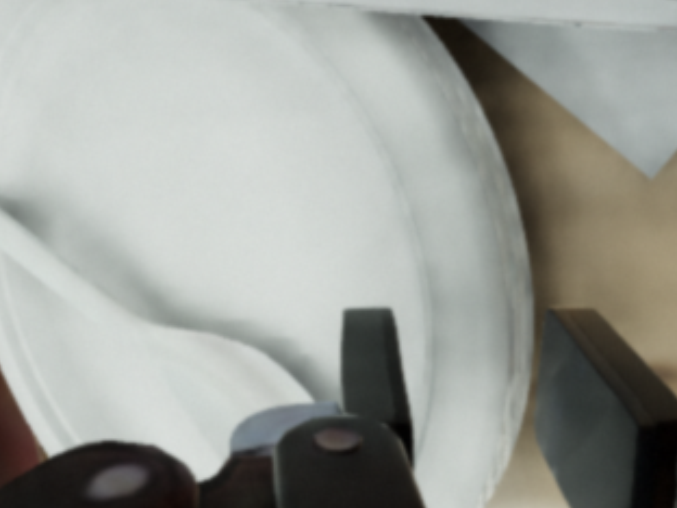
How far off is the surface at x=639, y=372 from the white plastic spoon @ x=192, y=359?
1: 170 millimeters
2: 108 millimeters
2
How far off is the surface at x=508, y=118 from the surface at x=380, y=229?
1: 30 millimeters
2: 42 millimeters
1
How far off is the surface at x=172, y=124 from the surface at x=652, y=389?
1: 192 millimeters
2: 115 millimeters
2
